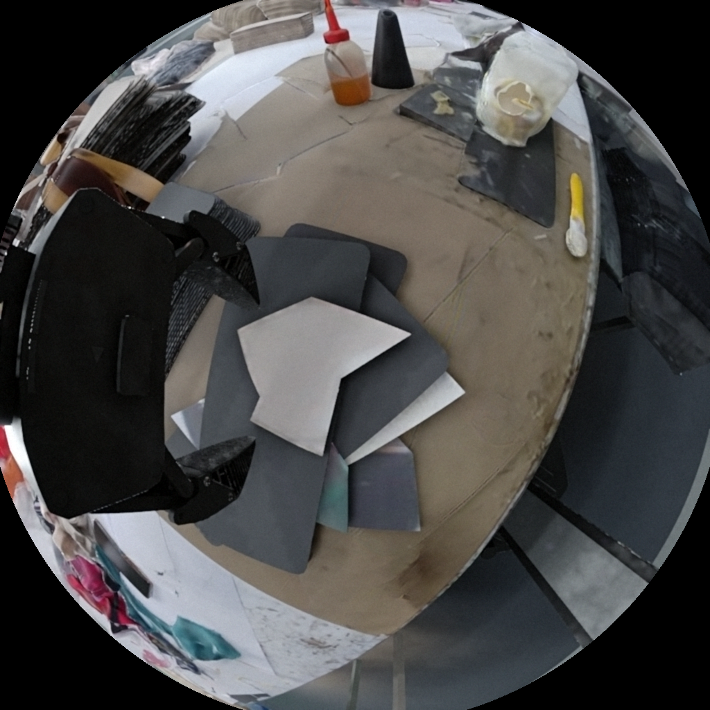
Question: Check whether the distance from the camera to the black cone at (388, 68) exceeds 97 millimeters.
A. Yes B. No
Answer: A

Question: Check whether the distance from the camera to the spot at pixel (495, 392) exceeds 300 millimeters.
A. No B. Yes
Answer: A

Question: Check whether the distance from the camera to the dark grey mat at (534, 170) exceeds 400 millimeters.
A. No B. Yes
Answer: A

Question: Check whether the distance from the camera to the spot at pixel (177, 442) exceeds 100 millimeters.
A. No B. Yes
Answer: B

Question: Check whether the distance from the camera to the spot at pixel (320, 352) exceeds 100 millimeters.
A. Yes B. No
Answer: A

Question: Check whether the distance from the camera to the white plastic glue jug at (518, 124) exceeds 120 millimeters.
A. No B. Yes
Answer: B

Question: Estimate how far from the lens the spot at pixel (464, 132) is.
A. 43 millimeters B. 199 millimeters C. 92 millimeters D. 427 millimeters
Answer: B

